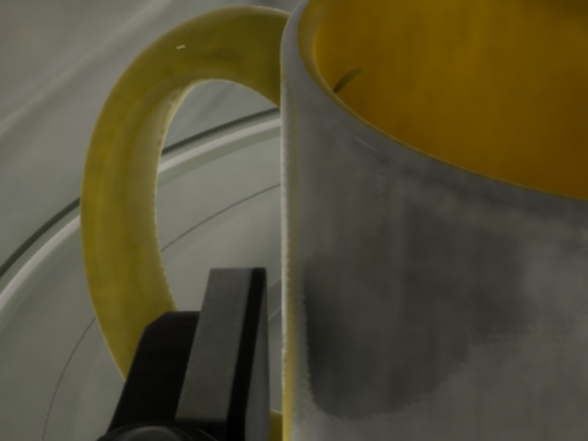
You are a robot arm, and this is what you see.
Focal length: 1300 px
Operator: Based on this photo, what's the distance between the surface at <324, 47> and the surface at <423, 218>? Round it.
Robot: 4 centimeters
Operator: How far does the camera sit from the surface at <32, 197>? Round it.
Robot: 29 centimeters
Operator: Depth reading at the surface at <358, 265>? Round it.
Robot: 14 centimeters
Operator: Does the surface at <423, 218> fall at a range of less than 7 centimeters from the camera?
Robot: no
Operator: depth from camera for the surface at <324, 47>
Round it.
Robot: 16 centimeters
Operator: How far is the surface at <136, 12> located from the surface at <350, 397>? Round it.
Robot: 19 centimeters
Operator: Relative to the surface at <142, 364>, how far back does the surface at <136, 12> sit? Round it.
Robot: 18 centimeters
